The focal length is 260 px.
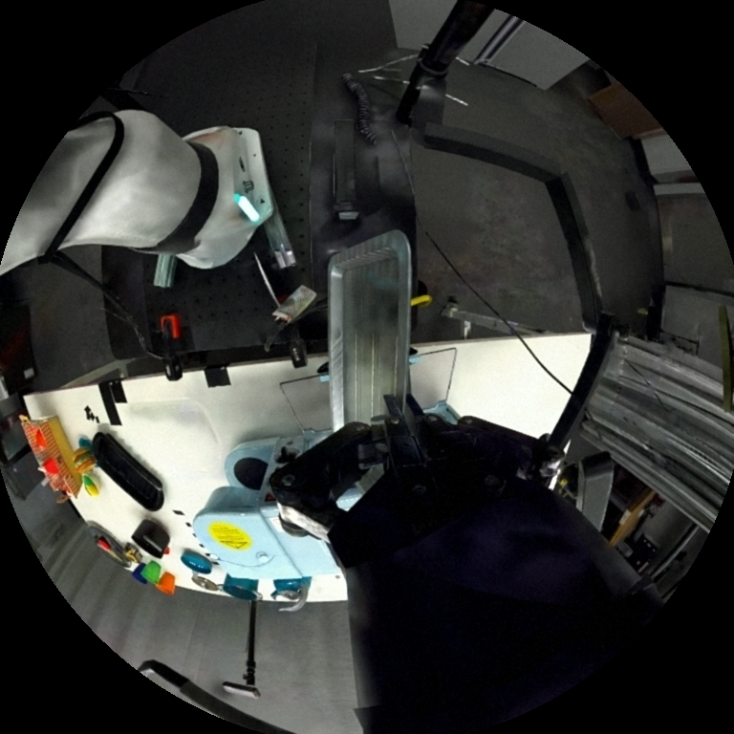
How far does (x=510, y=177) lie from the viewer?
1040mm

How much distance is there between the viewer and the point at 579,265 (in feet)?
0.648

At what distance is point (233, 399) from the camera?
1.433ft

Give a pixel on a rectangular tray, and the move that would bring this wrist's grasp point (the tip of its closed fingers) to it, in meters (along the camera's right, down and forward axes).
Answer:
[373,312], offset (-0.015, -0.071, 0.027)

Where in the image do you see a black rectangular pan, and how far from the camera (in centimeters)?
[124,476], 45.4 centimeters

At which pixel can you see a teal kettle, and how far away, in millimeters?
(298, 587), 552 millimeters

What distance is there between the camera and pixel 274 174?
12.03 inches

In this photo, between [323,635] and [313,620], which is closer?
[323,635]

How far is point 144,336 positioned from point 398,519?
518 millimetres

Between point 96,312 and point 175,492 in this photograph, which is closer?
point 175,492

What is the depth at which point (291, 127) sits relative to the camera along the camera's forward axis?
28.0cm

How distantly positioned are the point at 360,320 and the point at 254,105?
1.440 ft

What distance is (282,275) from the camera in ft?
1.171

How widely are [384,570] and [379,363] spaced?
0.546ft

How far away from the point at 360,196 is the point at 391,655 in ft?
1.466

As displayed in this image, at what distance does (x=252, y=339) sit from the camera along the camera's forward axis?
391 mm

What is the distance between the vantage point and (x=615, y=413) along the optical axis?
1196 millimetres

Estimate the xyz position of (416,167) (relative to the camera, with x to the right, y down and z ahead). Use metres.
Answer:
(0.238, -0.962, 0.998)

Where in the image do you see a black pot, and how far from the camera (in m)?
(143, 536), 0.426 m

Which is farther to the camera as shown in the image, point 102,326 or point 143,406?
point 102,326

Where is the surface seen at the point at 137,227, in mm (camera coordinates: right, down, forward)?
(-174, -105, 124)
